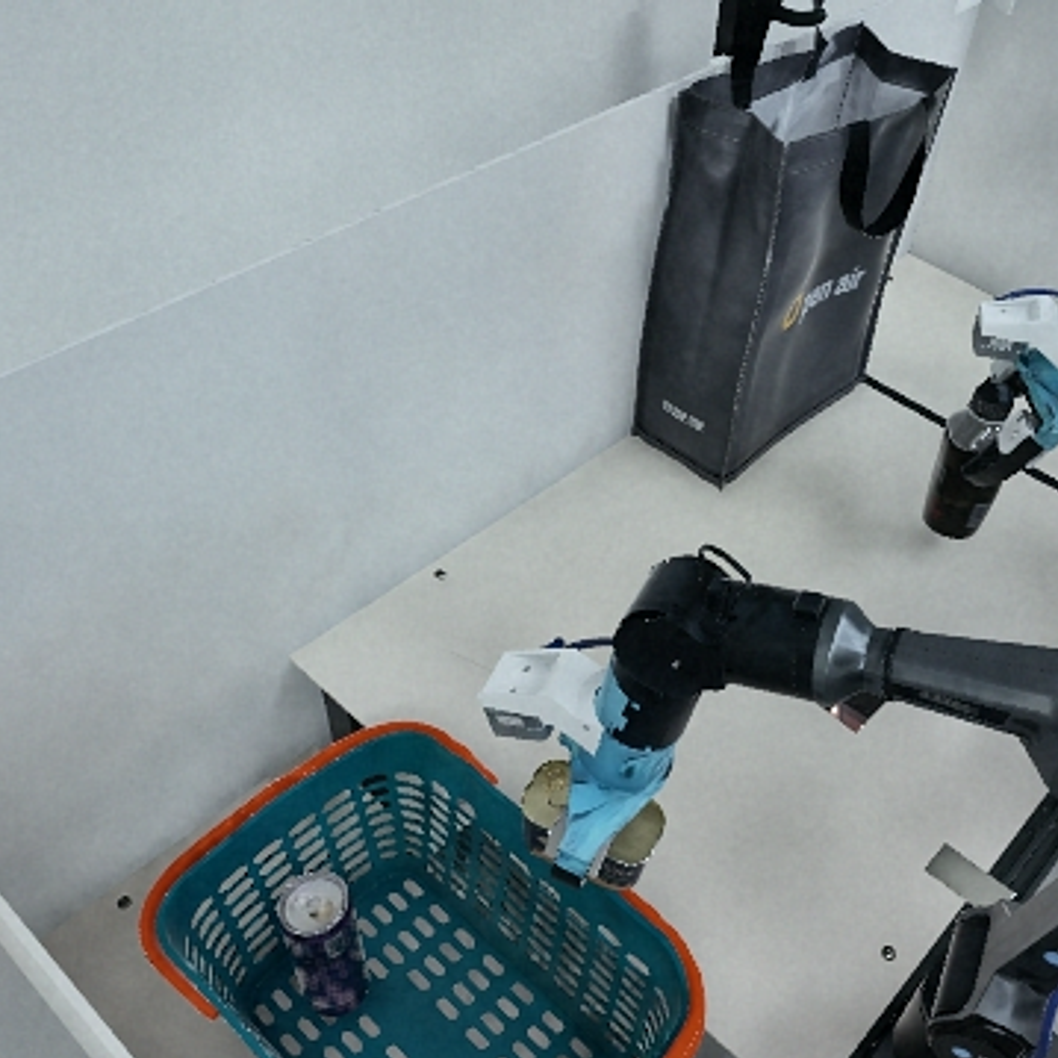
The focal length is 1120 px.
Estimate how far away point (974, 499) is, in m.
1.128
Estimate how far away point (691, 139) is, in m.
1.039
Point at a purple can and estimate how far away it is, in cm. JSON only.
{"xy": [328, 906], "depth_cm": 87.4}
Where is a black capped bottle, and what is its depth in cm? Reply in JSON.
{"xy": [962, 496], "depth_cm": 112.7}
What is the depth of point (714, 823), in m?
0.969
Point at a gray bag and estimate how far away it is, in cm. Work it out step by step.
Position in the image: (791, 310)
Endpoints: (700, 476), (831, 35)
Size in the image = √((831 - 700)² + (476 - 35)²) = 460 px
Physical size ≈ 47.3 cm
Depth = focal length × physical size / size in the image = 1120 × 47.3 / 460 = 115.2 cm
